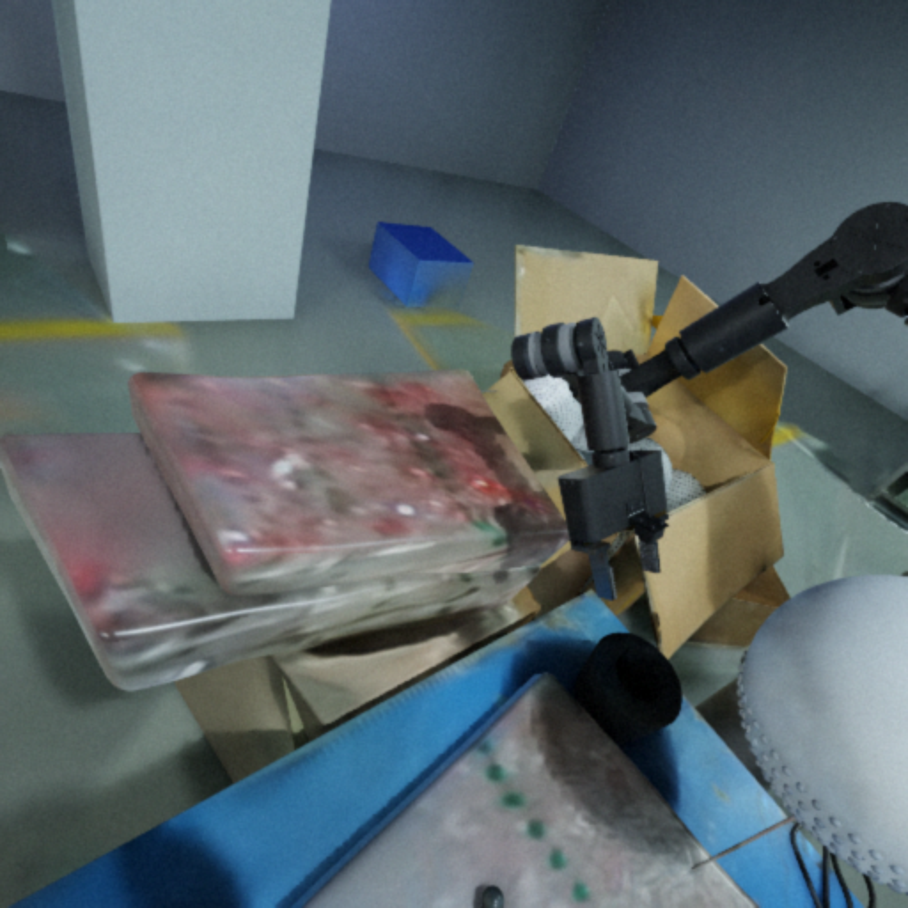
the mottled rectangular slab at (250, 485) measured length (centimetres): 49.6
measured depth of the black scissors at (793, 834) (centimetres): 60.5
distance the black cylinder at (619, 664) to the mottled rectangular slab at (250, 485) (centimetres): 52.2
